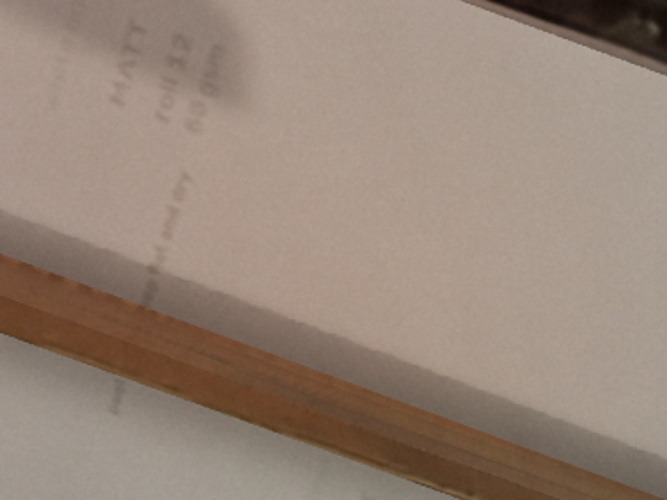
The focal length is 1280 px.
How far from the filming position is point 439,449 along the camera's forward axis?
0.764 ft

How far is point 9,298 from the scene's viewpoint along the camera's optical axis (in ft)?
0.74

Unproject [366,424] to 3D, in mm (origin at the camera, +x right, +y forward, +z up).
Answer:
(6, 231, -32)

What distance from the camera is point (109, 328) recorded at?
229 millimetres

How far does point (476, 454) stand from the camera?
0.24 meters

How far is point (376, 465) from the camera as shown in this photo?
0.23 meters

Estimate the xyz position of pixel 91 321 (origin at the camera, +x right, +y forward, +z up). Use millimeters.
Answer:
(-42, 230, -13)

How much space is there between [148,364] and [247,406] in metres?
0.02

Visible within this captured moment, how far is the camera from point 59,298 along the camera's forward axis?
0.23m

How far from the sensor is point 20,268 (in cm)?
24.0

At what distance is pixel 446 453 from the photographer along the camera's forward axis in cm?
23.2

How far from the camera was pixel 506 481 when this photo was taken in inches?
9.10

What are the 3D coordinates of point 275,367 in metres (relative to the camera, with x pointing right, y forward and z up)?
(-0.011, 0.240, -0.022)
